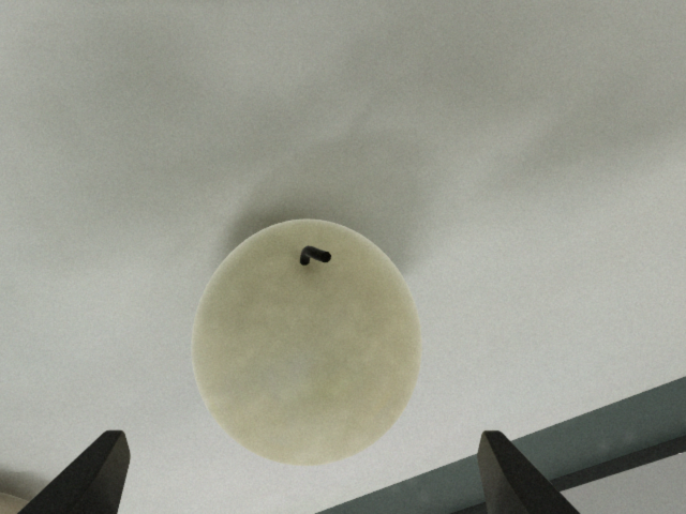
(1) How long would a straight line from the pale yellow pear at pixel column 312, row 359 to pixel column 359, row 310 be, in m? Just the number.
Solution: 0.017
(2) How far does the pale yellow pear at pixel column 312, row 359 lie from the point of view of this shot, in m? Just the number.
Solution: 0.123
(3) Could you estimate how far pixel column 359, row 310 is from the camera, in m? Just the number.
Solution: 0.126
